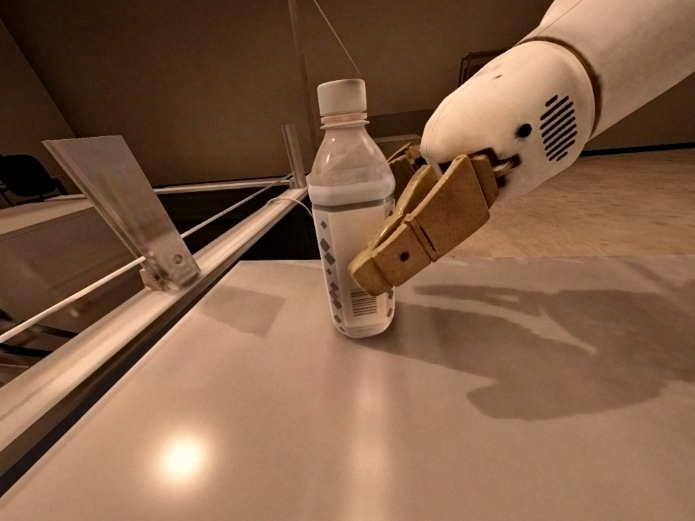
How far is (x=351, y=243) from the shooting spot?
16.0 cm

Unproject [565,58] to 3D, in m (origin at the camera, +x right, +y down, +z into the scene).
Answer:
(0.110, -0.103, 0.114)

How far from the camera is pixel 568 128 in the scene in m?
0.12

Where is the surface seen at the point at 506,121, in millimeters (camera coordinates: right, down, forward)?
(85, -74, 120)

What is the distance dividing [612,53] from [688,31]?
0.108ft

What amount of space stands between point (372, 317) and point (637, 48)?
21.7 cm

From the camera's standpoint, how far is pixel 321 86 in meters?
0.13

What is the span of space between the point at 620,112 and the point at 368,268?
0.17 metres

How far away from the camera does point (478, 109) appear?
0.418ft

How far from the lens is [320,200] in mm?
147

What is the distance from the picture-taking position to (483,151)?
5.28 inches

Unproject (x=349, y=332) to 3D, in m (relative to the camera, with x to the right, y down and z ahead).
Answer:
(0.002, 0.067, 0.208)

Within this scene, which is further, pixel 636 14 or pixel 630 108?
pixel 630 108

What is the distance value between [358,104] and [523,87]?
8.7 cm

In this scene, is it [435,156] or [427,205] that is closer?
[427,205]

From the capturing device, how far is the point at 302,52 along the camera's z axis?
64.1 centimetres

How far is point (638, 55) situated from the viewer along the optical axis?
113 mm

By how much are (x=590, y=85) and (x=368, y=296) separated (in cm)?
17.7

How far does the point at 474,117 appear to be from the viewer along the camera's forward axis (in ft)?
0.42

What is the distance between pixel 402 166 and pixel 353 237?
8.1 centimetres
